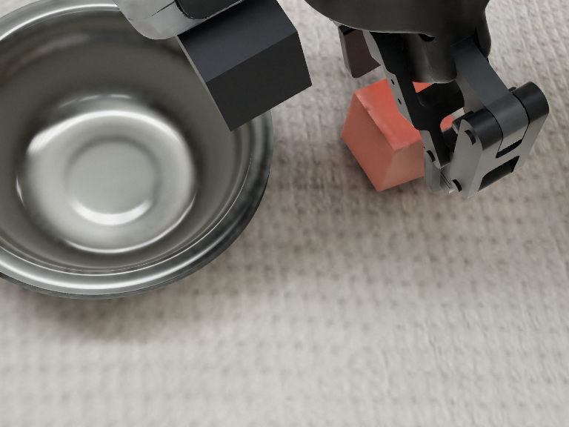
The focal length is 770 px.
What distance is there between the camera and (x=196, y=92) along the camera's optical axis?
338mm

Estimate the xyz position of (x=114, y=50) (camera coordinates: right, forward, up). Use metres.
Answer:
(-0.074, 0.337, 0.071)

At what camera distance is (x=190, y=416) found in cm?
30.4

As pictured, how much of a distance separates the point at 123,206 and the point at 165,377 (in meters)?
0.077

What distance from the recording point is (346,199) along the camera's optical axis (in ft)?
1.185

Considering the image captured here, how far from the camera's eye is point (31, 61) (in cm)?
32.5

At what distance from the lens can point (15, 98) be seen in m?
0.328

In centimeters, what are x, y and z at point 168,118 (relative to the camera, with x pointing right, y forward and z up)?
(-5.3, 35.2, 4.3)

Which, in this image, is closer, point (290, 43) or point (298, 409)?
point (290, 43)

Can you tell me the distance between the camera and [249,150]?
307mm

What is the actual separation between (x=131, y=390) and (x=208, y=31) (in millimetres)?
171

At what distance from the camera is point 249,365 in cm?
31.7

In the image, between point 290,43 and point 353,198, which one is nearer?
point 290,43

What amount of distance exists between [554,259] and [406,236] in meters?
0.070

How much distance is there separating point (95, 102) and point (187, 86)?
4.5 centimetres

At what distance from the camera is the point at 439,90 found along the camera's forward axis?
28.4 centimetres

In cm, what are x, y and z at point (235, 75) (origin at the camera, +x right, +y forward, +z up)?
(-1.2, 18.5, 3.3)

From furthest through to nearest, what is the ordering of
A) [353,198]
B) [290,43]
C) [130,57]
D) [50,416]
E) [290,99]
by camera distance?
1. [290,99]
2. [353,198]
3. [130,57]
4. [50,416]
5. [290,43]

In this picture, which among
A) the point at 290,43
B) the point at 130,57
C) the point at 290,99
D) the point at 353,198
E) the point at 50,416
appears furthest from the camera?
the point at 290,99

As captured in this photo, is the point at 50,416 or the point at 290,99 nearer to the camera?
the point at 50,416

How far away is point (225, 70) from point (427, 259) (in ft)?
0.637

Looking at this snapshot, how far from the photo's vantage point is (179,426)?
30.1 centimetres

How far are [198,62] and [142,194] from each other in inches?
6.39
